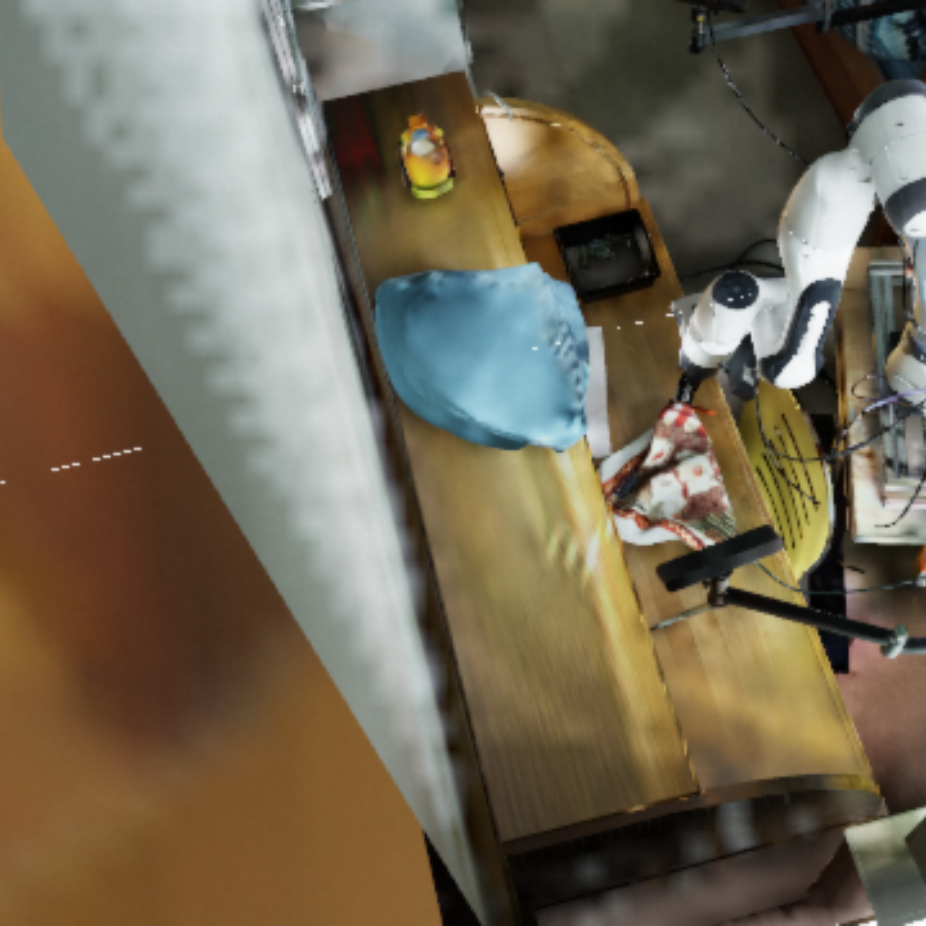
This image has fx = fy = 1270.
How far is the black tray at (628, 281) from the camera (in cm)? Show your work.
Physical size ≈ 16.7 cm
Edge pixels: (566, 267), (650, 243)
Apparent size = √((650 − 566)² + (267 − 243)²) = 87 px
Depth = focal length × physical size / apparent size = 1270 × 16.7 / 87 = 243.8 cm
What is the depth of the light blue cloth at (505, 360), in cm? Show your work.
Physical size ≈ 29.6 cm
Edge pixels: (386, 369), (588, 354)
Apparent size = √((588 − 386)² + (369 − 354)²) = 203 px
Depth = focal length × physical size / apparent size = 1270 × 29.6 / 203 = 185.2 cm
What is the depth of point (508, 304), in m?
1.794
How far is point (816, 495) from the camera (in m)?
2.150
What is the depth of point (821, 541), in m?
2.106
